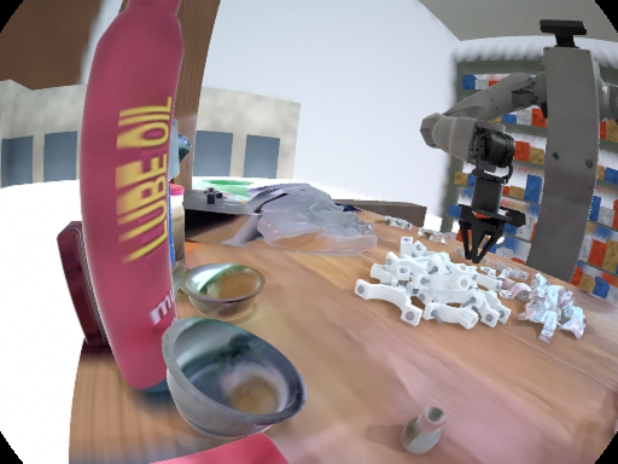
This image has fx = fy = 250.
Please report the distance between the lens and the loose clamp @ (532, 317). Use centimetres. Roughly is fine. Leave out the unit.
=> 22
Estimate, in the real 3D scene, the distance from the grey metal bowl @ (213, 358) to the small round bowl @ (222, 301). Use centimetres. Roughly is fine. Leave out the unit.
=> 5
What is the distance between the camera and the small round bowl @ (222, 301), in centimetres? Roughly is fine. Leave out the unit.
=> 19
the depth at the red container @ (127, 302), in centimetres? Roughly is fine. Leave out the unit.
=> 10
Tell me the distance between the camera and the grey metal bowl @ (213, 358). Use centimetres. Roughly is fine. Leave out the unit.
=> 14
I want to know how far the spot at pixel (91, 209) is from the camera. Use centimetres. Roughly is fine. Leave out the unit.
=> 9
